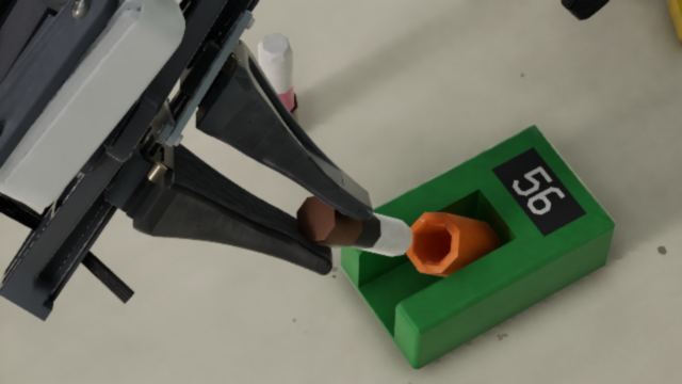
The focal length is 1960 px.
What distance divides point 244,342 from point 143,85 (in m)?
0.198

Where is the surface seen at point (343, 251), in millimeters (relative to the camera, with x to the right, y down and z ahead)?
(1, 23, 761)

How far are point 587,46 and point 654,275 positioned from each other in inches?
4.50

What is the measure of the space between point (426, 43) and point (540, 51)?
0.049m

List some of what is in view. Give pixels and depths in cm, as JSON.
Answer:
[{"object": "green block", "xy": [463, 286], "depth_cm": 73.6}]

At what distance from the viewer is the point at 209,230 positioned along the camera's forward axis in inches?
26.18

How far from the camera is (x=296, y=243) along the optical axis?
2.210 ft

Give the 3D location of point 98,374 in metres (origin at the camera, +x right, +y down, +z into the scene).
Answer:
(-0.093, 0.070, 0.752)

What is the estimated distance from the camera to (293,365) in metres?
0.755

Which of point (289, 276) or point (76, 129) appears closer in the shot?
point (76, 129)

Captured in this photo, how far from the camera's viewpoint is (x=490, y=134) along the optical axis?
0.812 m

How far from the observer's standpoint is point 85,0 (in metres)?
0.574

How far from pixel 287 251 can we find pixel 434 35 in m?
0.196

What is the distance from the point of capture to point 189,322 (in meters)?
0.764

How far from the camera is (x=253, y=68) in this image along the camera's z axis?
681 mm

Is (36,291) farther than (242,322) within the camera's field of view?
No

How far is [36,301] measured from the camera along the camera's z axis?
0.678 m

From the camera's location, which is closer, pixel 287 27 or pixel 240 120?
pixel 240 120
